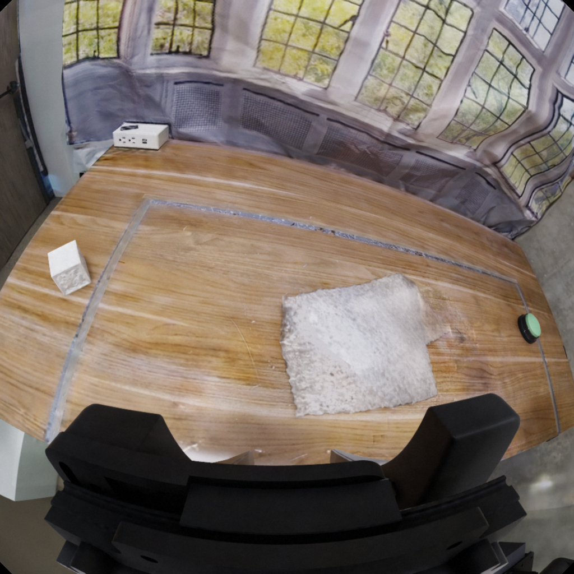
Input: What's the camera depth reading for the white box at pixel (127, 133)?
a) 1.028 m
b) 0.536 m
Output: b)
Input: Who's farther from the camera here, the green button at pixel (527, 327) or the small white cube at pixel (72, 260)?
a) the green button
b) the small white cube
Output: a)
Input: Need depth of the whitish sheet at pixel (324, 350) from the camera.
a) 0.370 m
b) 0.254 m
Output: a)
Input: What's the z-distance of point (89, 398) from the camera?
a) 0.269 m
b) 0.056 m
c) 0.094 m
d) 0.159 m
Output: a)
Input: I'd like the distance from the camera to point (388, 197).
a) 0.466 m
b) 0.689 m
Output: b)
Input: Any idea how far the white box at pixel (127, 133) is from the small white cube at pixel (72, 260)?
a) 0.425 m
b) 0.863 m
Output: a)
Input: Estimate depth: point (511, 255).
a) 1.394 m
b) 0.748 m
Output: b)
